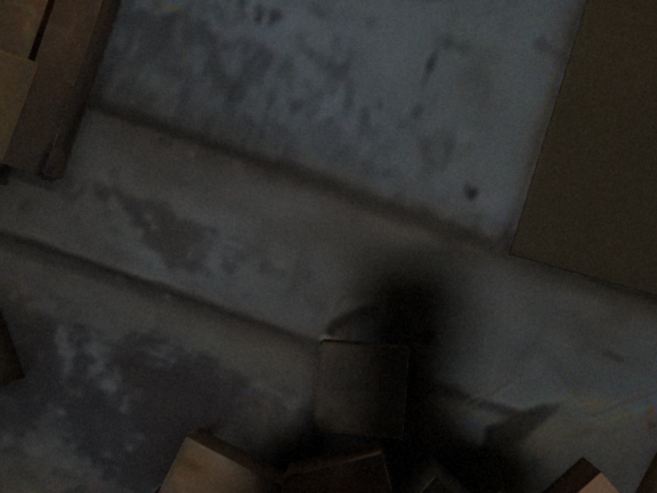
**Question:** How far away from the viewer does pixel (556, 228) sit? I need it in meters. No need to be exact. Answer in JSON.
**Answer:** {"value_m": 0.23}

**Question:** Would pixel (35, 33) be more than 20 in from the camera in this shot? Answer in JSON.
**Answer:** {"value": false}

